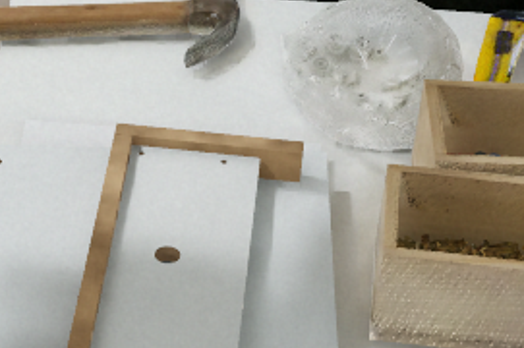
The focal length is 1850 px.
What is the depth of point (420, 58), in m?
1.52
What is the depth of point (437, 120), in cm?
138.2
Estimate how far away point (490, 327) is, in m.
1.29
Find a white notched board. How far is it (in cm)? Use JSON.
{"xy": [134, 312], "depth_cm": 124.8}
